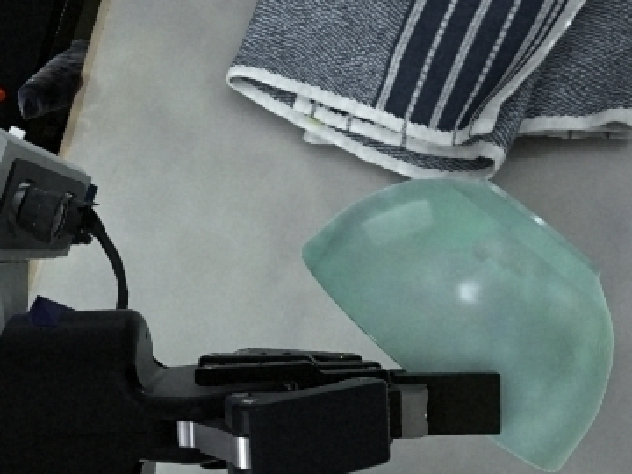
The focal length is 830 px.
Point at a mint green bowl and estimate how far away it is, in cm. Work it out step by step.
Pixel: (494, 283)
Endpoints: (356, 200), (602, 398)
Size in the image = √((602 - 356)² + (398 - 200)²) = 316 px
Physical size ≈ 12.4 cm
Depth = focal length · physical size / size in the image = 830 · 12.4 / 316 = 32.6 cm
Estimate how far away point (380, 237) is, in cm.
32.5
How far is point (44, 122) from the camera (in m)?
0.720
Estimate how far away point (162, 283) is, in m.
0.614
